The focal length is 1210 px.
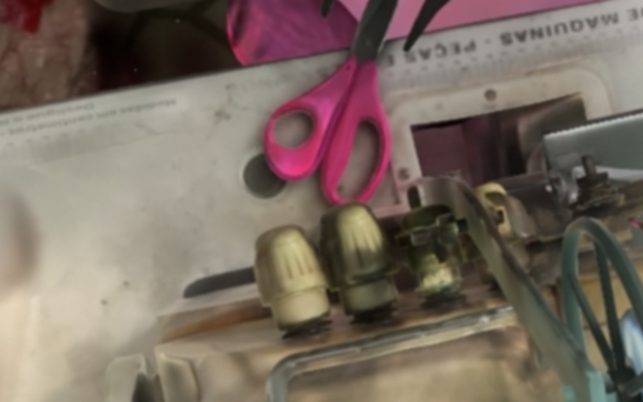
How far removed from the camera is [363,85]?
0.691 metres

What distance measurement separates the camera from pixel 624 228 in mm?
475

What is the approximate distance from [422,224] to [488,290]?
1.66 inches

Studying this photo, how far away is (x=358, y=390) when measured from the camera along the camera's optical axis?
0.502 m

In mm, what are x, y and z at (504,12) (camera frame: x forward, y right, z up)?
(815, 125, 128)

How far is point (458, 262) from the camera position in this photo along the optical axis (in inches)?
20.35

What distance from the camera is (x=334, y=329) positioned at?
1.723 feet

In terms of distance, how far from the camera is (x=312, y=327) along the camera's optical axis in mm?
518

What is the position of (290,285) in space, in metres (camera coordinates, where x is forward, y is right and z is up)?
(0.516, -0.013, -0.036)

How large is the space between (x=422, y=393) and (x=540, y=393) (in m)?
0.049

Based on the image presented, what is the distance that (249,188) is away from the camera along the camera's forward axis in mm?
702

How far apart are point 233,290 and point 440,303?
18.7cm

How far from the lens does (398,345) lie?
478 millimetres
